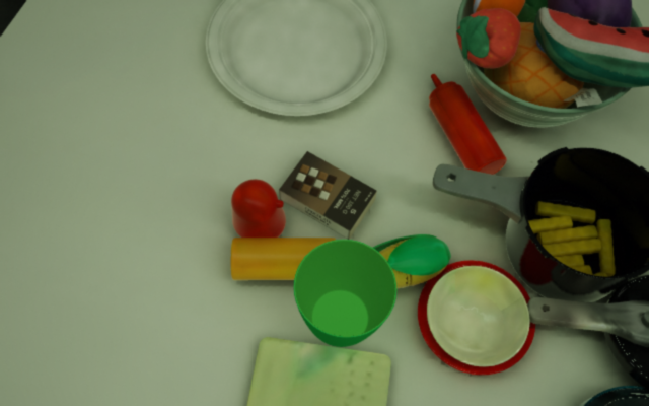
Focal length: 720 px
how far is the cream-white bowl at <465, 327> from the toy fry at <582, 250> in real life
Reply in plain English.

A string stretched from the toy fry at <582, 250> to the cream-white bowl at <465, 327> would measure 127 mm.

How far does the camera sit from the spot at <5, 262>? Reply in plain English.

The camera sees the spot at <5, 262> at a depth of 622 mm.

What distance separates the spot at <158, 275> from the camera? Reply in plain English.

From the viewpoint of this photo, the spot at <158, 275> is 621 mm away.

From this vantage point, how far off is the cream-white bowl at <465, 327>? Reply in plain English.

The camera is separated from the cream-white bowl at <465, 327> by 603 mm.

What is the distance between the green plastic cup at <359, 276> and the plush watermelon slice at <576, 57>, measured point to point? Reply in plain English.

Taking depth into account, the green plastic cup at <359, 276> and the plush watermelon slice at <576, 57> are 253 mm apart.

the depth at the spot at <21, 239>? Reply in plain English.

The spot at <21, 239> has a depth from the camera of 632 mm.

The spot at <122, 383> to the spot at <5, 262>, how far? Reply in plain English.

The spot at <5, 262> lies at a distance from the spot at <122, 383> of about 152 mm.

